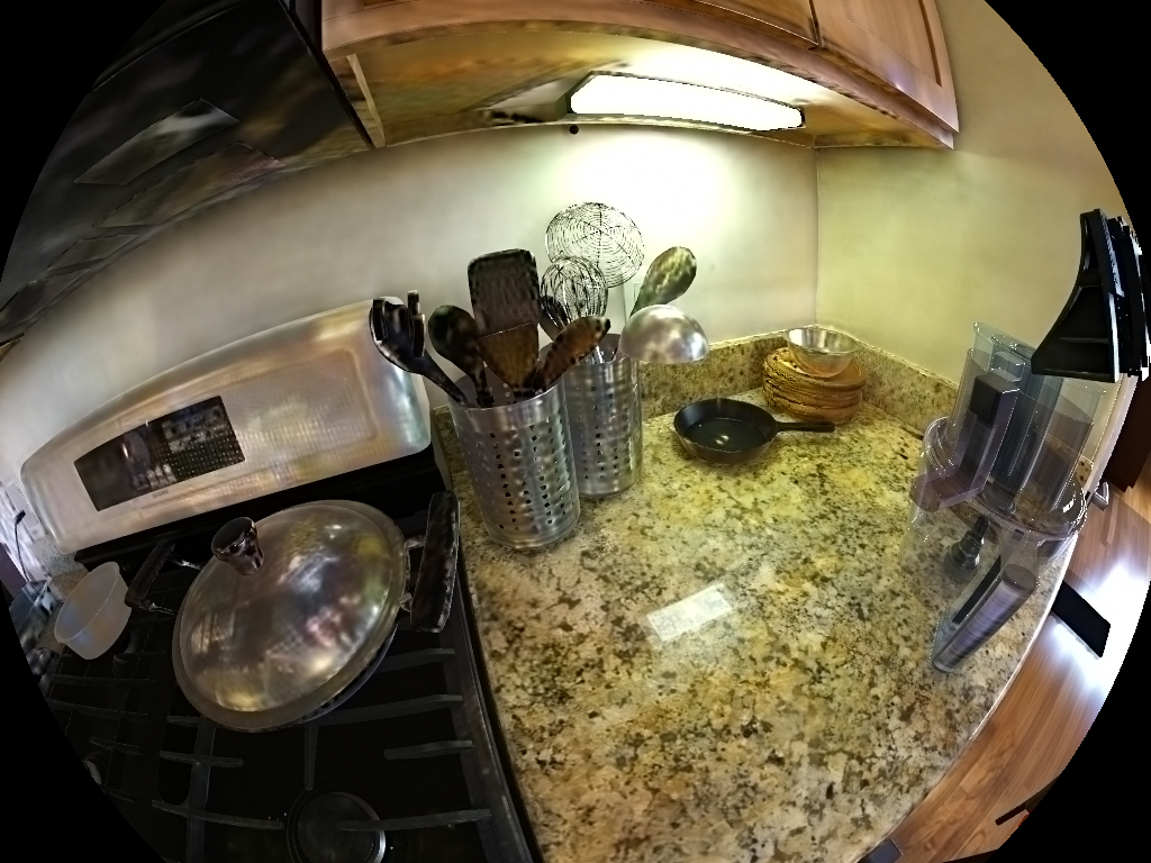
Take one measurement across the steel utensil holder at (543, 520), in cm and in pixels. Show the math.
Physical size ≈ 11.2 cm
Edge pixels: (465, 464), (572, 449)
Size in pixels = √((572 − 465)² + (464 − 449)²) = 108 px
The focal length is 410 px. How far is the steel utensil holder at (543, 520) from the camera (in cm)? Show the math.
Distance = focal length × physical size ÷ size in pixels = 410 × 11.2 ÷ 108 = 42.5 cm
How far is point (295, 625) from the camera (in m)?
0.222
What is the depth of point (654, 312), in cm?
35.4
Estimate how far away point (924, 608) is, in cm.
27.9
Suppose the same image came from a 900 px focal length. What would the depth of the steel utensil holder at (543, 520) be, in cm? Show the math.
Distance = focal length × physical size ÷ size in pixels = 900 × 11.2 ÷ 108 = 93.3 cm
